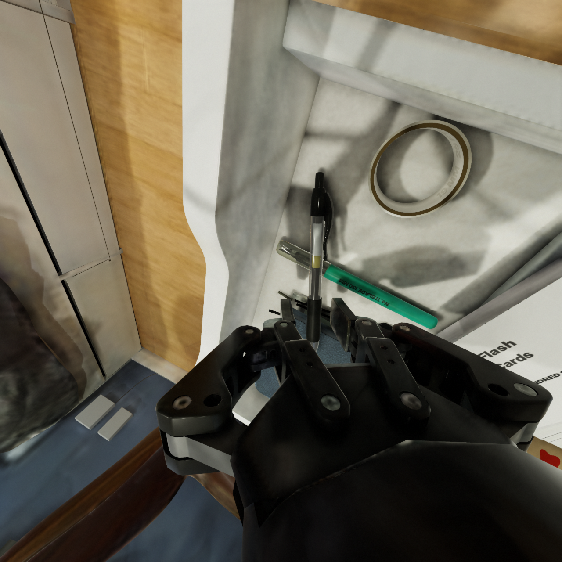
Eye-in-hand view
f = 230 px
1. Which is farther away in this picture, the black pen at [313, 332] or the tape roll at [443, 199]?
The black pen.
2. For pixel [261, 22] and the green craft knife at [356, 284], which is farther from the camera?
The green craft knife at [356, 284].
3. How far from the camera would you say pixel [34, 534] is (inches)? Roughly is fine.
About 18 inches.
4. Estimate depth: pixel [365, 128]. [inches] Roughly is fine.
About 5 inches.
